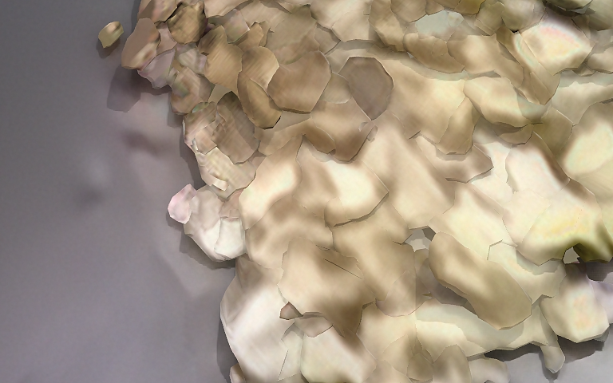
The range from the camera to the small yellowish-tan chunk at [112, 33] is 426 mm.
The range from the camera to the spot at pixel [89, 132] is 388 mm.
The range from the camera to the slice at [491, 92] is 360 mm.
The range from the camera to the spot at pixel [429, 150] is 354 mm.
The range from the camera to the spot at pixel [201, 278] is 330 mm.
